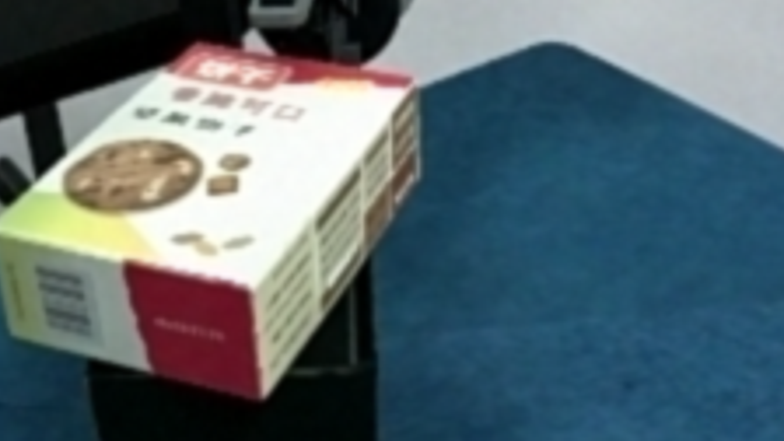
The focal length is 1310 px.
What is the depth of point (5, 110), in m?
1.41
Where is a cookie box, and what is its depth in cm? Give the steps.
Pixel: (288, 190)
Edges: (56, 166), (370, 248)
Size in the image = √((370 - 56)² + (248 - 166)²) = 325 px
True size ≈ 11.8 cm
Distance from the camera = focal length × true size / size in the image = 1310 × 11.8 / 325 = 47.6 cm
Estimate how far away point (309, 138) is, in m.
0.48
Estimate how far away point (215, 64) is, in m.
0.53
